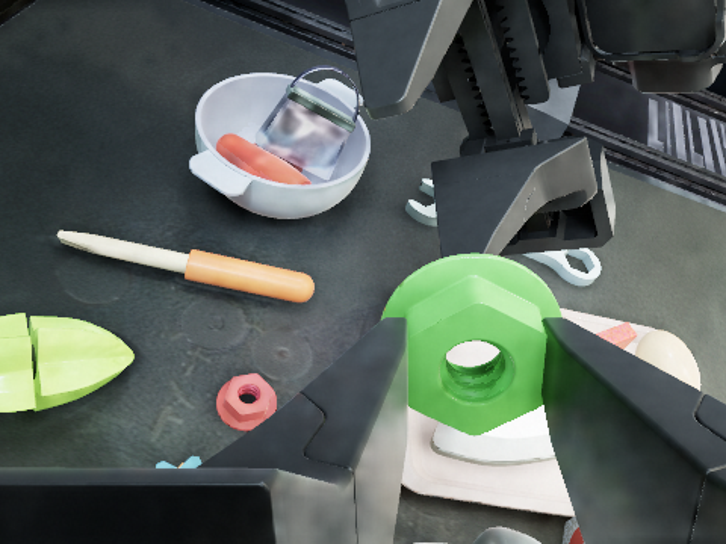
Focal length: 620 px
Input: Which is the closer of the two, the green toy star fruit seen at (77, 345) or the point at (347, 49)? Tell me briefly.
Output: That's the green toy star fruit seen at (77, 345).
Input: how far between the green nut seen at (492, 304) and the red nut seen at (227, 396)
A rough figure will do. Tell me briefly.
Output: Around 27 cm.
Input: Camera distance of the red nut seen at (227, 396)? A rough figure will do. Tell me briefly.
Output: Approximately 34 cm.
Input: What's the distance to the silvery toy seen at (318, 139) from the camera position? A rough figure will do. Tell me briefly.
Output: Depth: 45 cm.
